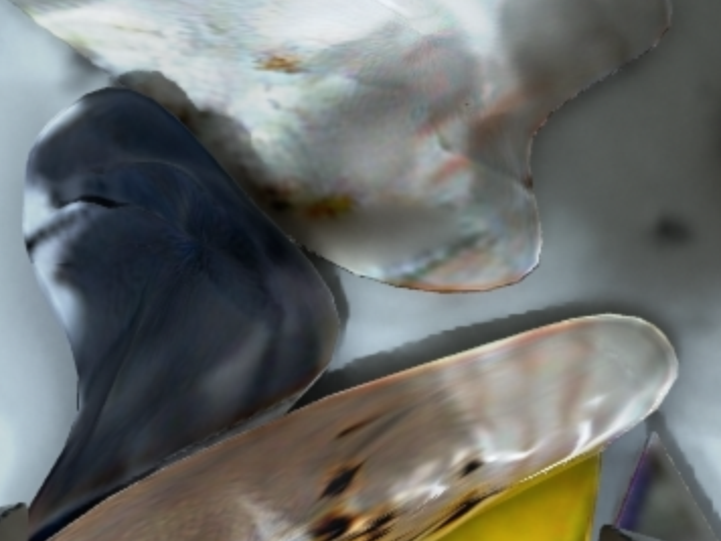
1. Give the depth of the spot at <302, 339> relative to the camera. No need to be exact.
about 15 in
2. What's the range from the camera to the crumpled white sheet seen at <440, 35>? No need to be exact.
about 17 in
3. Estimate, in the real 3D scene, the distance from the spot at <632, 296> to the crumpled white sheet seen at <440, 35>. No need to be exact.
about 4 in
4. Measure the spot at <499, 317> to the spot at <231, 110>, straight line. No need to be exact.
about 4 in
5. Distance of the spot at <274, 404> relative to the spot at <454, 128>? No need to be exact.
about 4 in
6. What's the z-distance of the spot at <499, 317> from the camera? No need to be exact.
about 16 in
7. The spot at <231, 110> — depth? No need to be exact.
about 17 in
